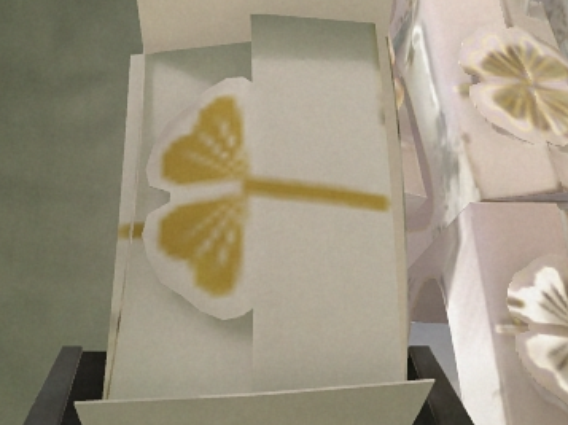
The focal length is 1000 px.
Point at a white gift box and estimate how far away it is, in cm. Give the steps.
Location: (229, 255)
Opposite edges: (116, 249), (407, 249)
Size in the image = 407 − 116 = 291 px
Physical size ≈ 5.5 cm
Distance = focal length × physical size ÷ size in the image = 1000 × 5.5 ÷ 291 = 18.9 cm
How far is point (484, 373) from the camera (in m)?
0.29
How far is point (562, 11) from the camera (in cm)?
38.5
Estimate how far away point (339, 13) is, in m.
0.20
